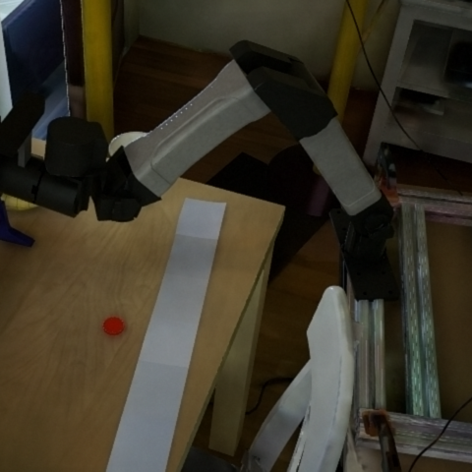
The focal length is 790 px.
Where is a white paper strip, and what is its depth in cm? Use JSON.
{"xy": [142, 446], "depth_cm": 104.0}
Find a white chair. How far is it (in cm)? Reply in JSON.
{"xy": [331, 339], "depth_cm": 99.7}
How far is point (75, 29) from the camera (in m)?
2.089
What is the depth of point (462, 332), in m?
1.215
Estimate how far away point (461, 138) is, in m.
2.501
